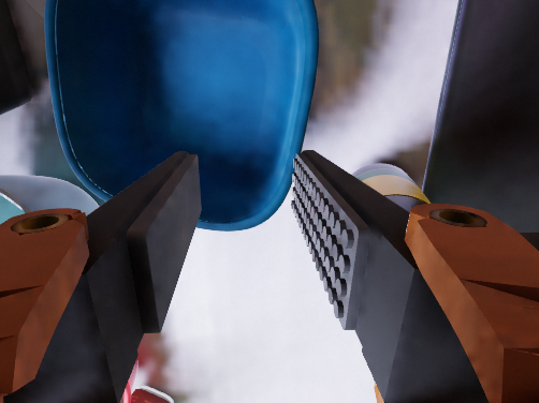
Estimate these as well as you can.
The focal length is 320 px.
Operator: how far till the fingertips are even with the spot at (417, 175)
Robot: 147 mm
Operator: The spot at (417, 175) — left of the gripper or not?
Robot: nope
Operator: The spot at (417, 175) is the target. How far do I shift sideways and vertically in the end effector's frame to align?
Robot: 141 mm right, 36 mm down
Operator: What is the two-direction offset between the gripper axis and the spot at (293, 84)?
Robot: 37 mm right, 33 mm up
